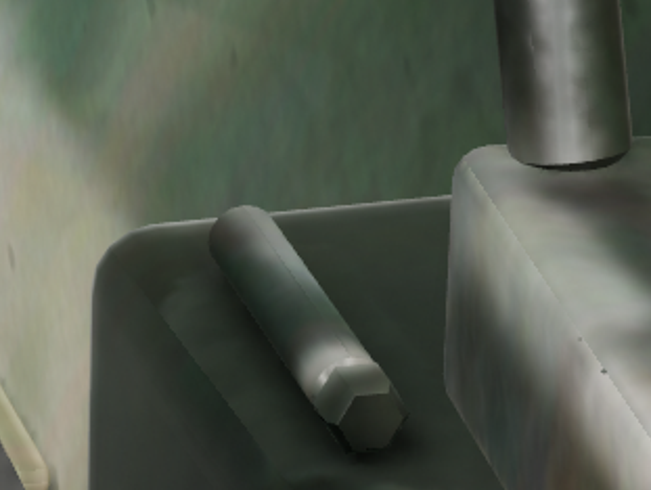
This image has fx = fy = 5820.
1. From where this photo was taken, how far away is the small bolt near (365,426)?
0.632m
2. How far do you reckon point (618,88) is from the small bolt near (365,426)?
0.176m
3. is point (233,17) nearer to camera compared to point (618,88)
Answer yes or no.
no
